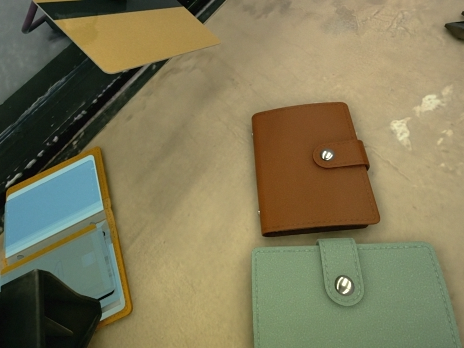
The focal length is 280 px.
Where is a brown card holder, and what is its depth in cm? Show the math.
Location: (299, 143)
Opposite edges: (308, 103), (320, 232)
Size in pixels = sqrt((320 - 308)^2 + (232 - 103)^2) = 130 px
Physical size: about 10.4 cm
Distance from the camera = focal length * physical size / size in pixels = 280 * 10.4 / 130 = 22.4 cm
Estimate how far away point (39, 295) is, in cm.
13.2
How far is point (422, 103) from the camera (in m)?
0.230
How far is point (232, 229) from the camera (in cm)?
21.6
